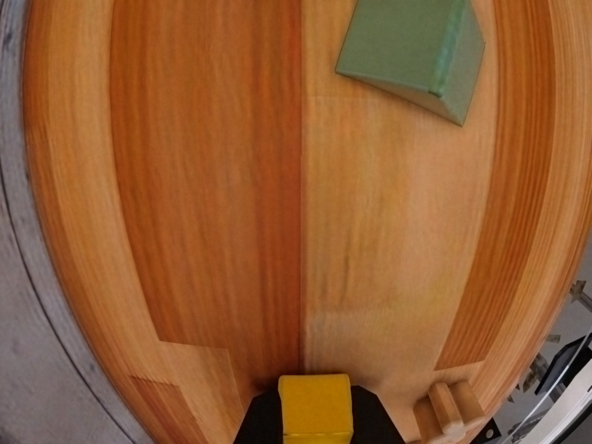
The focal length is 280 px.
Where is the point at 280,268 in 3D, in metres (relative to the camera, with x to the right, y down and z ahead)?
(-0.005, 0.014, 0.086)

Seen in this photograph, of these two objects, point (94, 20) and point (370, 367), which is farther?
point (370, 367)

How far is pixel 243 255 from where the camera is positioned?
0.085 meters

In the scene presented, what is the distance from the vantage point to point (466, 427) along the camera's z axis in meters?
0.088

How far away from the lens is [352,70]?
0.062m

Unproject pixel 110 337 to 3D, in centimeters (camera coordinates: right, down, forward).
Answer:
(-8.5, 5.3, 10.2)

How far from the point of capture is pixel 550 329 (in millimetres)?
101

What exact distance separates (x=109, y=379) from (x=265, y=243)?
0.129 metres

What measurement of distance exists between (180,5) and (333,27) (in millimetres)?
44

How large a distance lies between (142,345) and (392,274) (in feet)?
0.351

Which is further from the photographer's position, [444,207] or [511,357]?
[511,357]

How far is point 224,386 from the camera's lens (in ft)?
0.359

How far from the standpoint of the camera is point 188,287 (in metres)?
0.090

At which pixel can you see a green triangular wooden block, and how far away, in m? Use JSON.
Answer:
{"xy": [385, 47], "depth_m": 0.055}

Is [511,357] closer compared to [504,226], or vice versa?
[504,226]

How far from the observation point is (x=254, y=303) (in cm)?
9.1

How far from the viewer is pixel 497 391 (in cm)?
11.9

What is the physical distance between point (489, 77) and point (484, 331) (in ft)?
0.336
